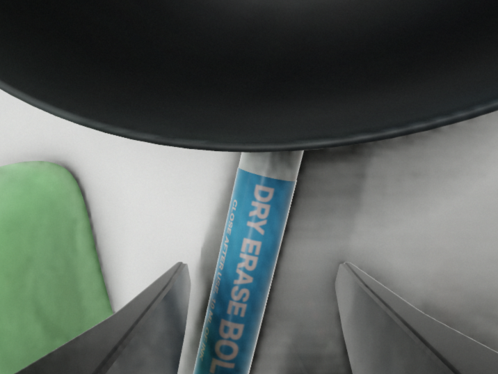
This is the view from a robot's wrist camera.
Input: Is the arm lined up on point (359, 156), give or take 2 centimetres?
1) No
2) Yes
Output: 1) No
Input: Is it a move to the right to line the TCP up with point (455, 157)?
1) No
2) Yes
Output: 2) Yes
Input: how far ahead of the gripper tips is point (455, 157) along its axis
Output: 1.9 centimetres.
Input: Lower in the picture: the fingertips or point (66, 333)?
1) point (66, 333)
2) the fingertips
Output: 1) point (66, 333)
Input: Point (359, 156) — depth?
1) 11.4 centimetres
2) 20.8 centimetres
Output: 1) 11.4 centimetres
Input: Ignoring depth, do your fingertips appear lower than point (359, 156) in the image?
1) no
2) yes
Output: 2) yes
